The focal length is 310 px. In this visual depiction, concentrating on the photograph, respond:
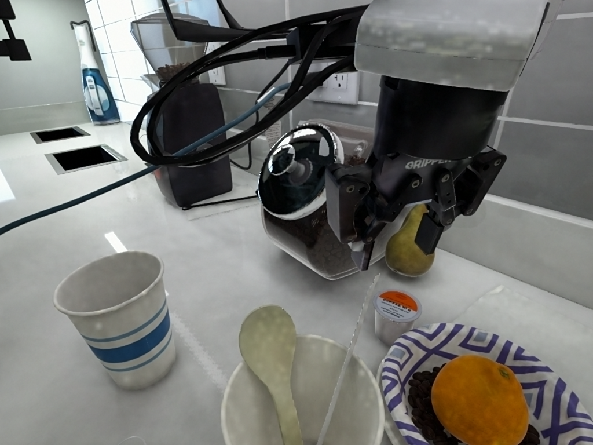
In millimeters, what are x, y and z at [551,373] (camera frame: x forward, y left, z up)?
(262, -217, -129)

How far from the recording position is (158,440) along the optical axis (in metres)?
0.259

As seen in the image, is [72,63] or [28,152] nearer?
[28,152]

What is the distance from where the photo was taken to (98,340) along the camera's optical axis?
253 mm

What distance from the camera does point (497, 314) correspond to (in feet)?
1.202

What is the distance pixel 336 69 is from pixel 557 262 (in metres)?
0.387

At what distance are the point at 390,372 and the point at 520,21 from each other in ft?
0.841

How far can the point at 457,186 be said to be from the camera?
10.83 inches

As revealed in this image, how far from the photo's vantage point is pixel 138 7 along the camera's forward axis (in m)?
1.038

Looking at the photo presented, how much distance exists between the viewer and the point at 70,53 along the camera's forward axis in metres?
1.453

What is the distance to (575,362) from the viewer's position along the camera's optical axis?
1.013 ft

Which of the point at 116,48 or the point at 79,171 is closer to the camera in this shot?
the point at 79,171

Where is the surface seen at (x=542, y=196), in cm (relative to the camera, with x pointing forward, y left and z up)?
(38.5, -30.9, 3.2)

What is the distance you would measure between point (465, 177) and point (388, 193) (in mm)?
87

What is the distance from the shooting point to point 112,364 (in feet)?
0.894

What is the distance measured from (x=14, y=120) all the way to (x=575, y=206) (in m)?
1.948

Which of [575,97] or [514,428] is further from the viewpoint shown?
[575,97]
